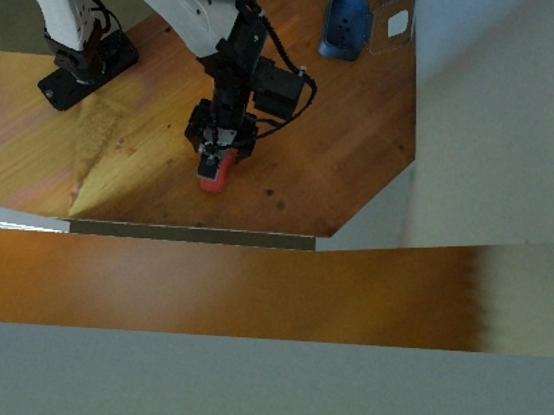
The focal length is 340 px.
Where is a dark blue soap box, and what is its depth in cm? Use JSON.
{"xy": [345, 36], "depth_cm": 73.0}
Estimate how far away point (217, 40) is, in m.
0.386
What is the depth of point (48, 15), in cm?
48.3
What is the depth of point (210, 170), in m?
0.528
